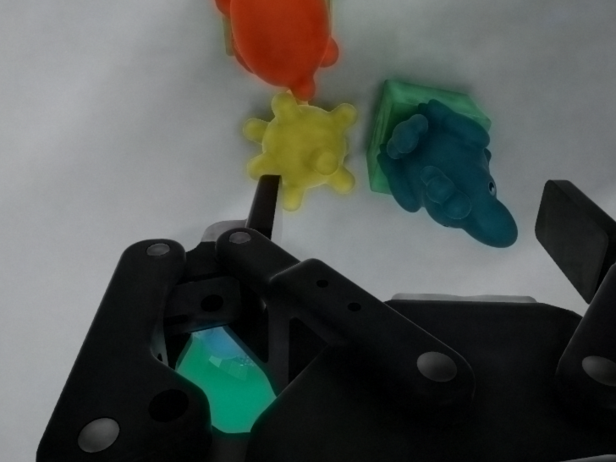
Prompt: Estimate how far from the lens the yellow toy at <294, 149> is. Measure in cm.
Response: 26.8 centimeters.

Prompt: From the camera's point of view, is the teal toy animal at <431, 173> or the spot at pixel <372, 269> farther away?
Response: The spot at pixel <372, 269> is further away.

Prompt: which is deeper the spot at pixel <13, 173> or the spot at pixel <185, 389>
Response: The spot at pixel <13, 173>, by depth.

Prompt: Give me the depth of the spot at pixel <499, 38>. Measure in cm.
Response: Estimated at 28.1 centimeters.

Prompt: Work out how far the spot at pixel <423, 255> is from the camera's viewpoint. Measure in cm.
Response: About 36.5 centimeters.

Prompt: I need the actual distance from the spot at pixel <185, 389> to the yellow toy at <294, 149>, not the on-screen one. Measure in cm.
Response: Just about 20.1 centimeters.

